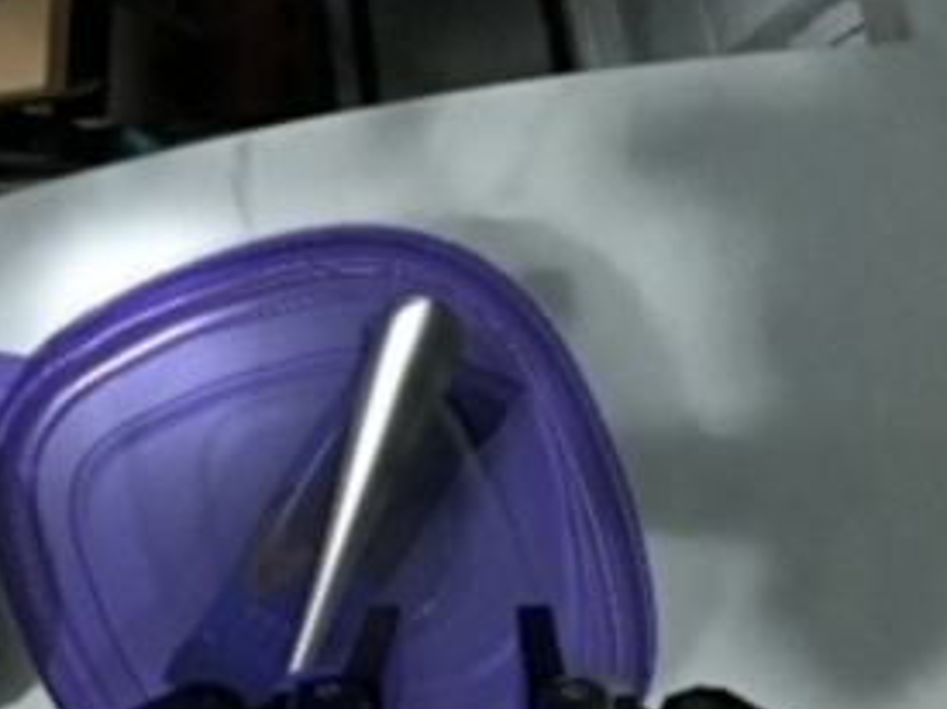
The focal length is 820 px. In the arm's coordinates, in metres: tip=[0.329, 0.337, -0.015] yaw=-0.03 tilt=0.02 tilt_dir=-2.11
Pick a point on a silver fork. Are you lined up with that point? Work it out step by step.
Silver fork: at (390, 366)
Going straight down, the gripper lands at: (463, 584)
Gap right in the picture ~ -0.016 m
Gap up in the picture ~ 0.056 m
Picture right, in the arm's axes = (cos(yaw), sin(yaw)) = (cos(-0.03), sin(-0.03)) = (1.000, -0.030)
Picture up, in the arm's axes = (-sin(yaw), cos(yaw)) = (0.030, 1.000)
Move = gap right * picture right + gap up * picture up = -0.016 * (1.000, -0.030) + 0.056 * (0.030, 1.000) = (-0.014, 0.056) m
Goal = tip + move = (0.329, 0.337) + (-0.014, 0.056) = (0.315, 0.393) m
Length of the move = sqrt((-0.014)**2 + 0.056**2) = 0.058 m
Lined up (within 0.02 m)? 0.058 >= 0.02, so no
